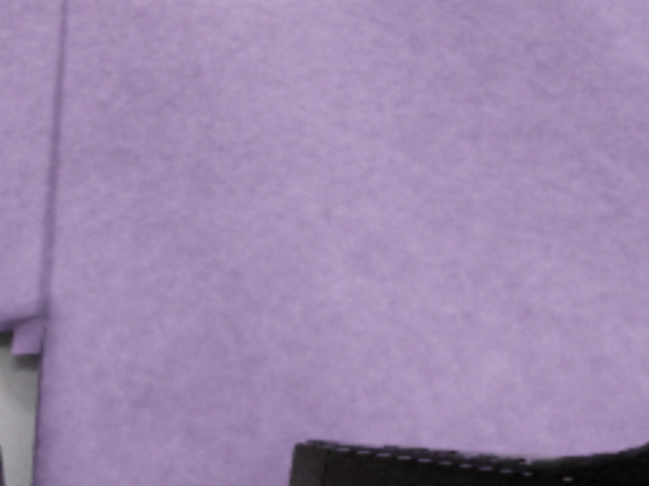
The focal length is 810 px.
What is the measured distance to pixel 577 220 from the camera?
182 millimetres

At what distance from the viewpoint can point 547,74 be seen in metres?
0.21

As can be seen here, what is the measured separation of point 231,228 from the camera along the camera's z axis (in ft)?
0.56

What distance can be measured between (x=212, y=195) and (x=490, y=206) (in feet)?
0.19

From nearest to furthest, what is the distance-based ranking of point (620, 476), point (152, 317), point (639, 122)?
point (620, 476)
point (152, 317)
point (639, 122)

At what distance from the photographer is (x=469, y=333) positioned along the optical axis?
0.16 metres

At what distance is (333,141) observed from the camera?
0.617ft

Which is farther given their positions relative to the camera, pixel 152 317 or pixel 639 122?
pixel 639 122

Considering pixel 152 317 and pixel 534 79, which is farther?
pixel 534 79

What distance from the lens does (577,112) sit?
0.660 ft

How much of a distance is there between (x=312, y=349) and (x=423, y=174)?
5.1 cm

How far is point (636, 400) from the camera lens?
0.522 feet

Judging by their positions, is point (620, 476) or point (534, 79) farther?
point (534, 79)

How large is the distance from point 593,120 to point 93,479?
5.34 inches

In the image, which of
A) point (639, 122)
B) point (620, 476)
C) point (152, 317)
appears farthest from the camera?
point (639, 122)

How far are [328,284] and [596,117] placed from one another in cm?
7.8

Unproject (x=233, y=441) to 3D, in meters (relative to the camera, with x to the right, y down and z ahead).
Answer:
(-0.016, 0.035, 0.144)

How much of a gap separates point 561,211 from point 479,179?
0.02 metres

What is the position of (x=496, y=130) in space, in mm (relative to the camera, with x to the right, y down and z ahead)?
(37, -25, 195)

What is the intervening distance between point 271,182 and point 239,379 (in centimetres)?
4.8

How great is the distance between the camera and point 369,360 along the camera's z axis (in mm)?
156

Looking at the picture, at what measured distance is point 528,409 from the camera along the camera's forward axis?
15.5 centimetres

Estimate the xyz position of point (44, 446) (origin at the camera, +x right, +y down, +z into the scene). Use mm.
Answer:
(-49, 36, 138)
